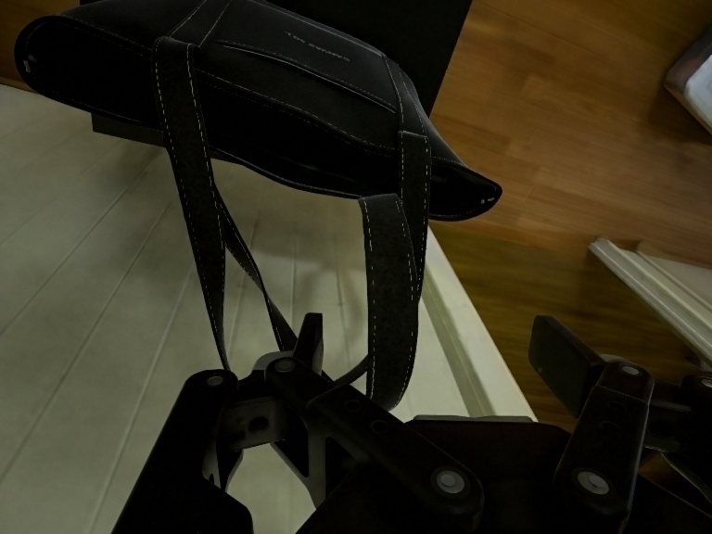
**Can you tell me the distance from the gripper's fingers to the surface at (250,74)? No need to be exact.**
Looks like 31 centimetres.

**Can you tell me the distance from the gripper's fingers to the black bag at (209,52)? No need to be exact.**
Looks like 33 centimetres.

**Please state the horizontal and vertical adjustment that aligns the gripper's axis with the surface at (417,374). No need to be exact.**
The sideways and vertical offset from the gripper's axis to the surface at (417,374) is 7 centimetres right and 26 centimetres down.

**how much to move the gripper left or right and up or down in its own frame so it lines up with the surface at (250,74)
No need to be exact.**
Move the gripper 13 centimetres left and 14 centimetres up.

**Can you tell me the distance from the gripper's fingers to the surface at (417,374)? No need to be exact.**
Looks like 44 centimetres.

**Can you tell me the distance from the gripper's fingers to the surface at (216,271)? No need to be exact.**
Looks like 20 centimetres.

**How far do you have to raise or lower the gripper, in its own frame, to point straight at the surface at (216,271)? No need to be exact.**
You'd move 2 centimetres down.

